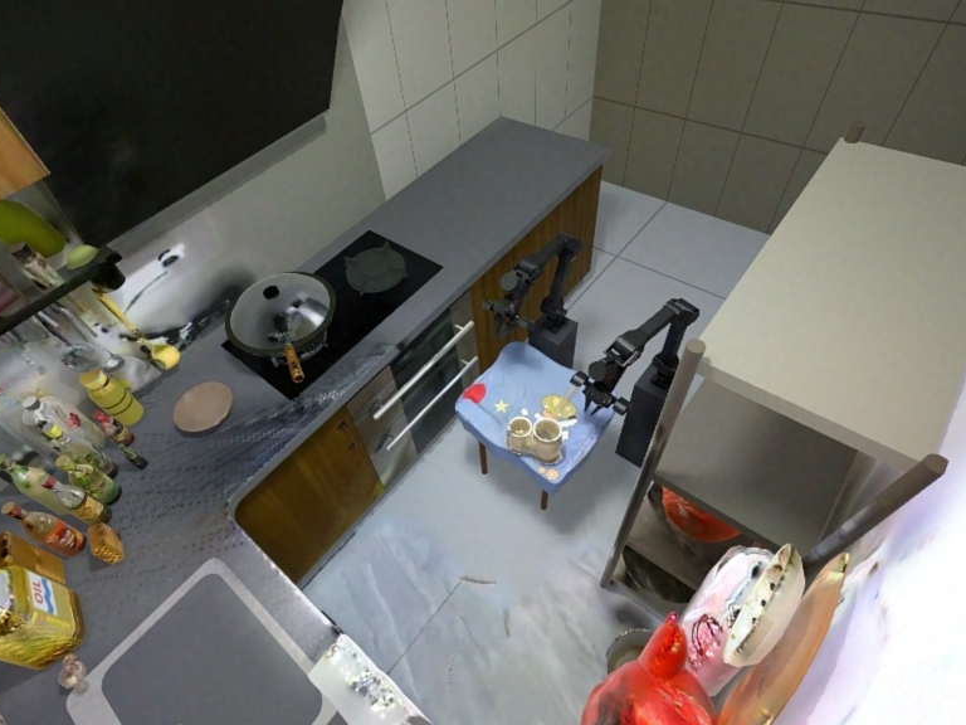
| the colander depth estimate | 0.7 m |
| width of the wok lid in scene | 0.3 m |
